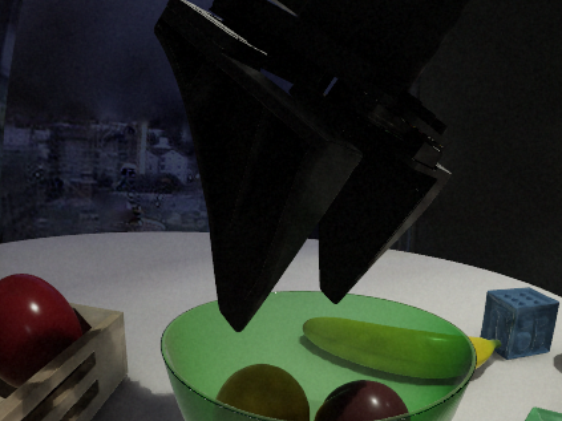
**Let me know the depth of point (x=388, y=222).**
approximately 19.1 cm

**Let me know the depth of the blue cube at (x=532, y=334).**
approximately 32.9 cm

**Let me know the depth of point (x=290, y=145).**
approximately 12.8 cm

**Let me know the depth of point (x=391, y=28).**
approximately 13.4 cm

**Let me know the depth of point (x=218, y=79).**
approximately 13.9 cm

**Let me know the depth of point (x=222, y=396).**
approximately 20.4 cm

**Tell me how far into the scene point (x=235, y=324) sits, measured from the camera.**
approximately 14.5 cm

